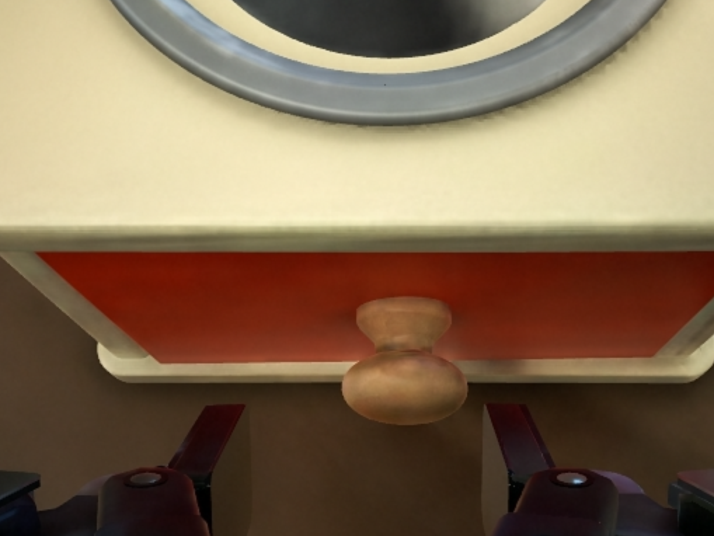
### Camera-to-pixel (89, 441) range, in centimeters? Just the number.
23.7

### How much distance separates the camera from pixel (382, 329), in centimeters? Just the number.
18.1

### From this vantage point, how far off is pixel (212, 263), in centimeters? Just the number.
15.9

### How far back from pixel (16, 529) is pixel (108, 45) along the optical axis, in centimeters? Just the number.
2.1

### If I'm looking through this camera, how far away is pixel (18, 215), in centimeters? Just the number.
13.4

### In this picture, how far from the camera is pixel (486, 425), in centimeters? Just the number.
16.8

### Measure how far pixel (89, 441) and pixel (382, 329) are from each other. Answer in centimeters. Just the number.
9.3

